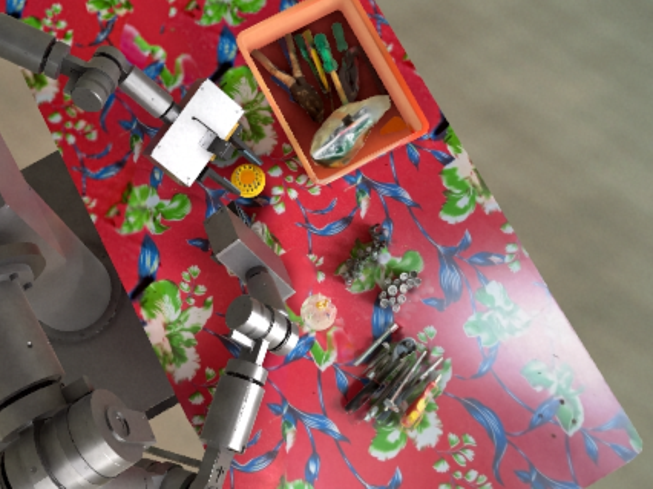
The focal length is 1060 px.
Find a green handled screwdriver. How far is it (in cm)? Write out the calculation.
Position in the image: (328, 63)
Endpoints: (317, 33), (345, 103)
Apparent size = √((345 - 317)² + (103 - 33)²) = 75 px
True size ≈ 12.9 cm
Distance from the camera = focal length · true size / apparent size = 1060 · 12.9 / 75 = 182.3 cm
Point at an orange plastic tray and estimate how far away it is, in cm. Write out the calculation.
Position in the image: (321, 9)
Endpoints: (291, 7), (373, 159)
Apparent size = √((373 - 291)² + (159 - 7)²) = 173 px
True size ≈ 28.0 cm
Distance from the camera = focal length · true size / apparent size = 1060 · 28.0 / 173 = 171.6 cm
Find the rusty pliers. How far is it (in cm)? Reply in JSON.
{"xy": [305, 95], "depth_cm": 173.0}
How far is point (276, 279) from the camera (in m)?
1.57
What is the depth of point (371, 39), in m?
1.71
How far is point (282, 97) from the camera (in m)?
1.75
